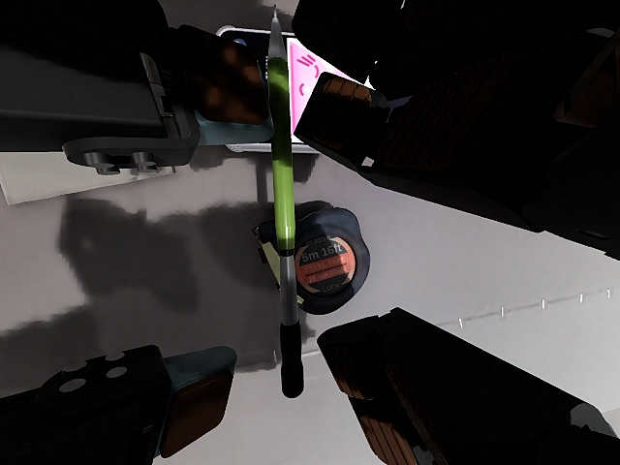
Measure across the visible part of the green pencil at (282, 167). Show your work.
True size ≈ 14.2 cm
Edge pixels: (275, 5), (293, 397)
Size in pixels = √((293 − 275)² + (397 − 5)²) = 392 px
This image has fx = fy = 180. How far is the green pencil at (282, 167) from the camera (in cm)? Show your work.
Depth = focal length × true size ÷ size in pixels = 180 × 14.2 ÷ 392 = 6.5 cm
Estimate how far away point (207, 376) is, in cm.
6.1
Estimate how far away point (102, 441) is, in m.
0.043
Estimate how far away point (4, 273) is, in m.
0.129
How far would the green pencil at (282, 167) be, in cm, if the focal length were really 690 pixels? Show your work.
Depth = focal length × true size ÷ size in pixels = 690 × 14.2 ÷ 392 = 25.0 cm
